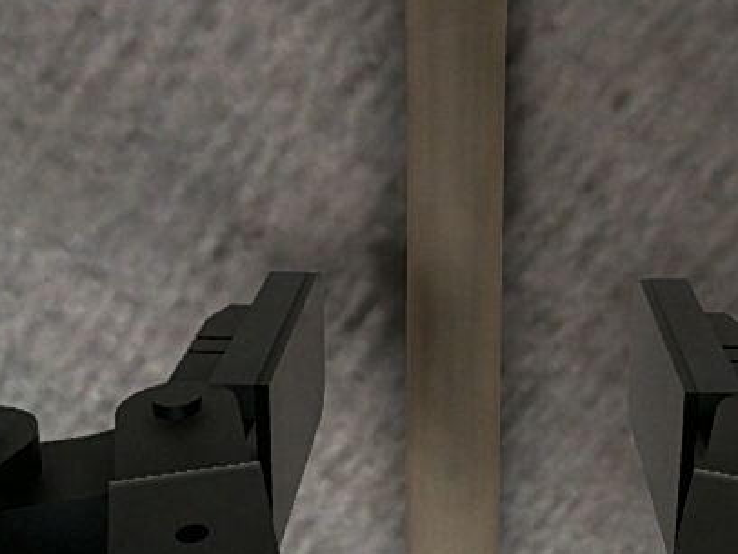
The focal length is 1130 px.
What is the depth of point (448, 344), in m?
0.169
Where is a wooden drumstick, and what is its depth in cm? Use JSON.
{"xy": [449, 162], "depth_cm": 16.3}
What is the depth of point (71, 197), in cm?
18.1
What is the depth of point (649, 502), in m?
0.193
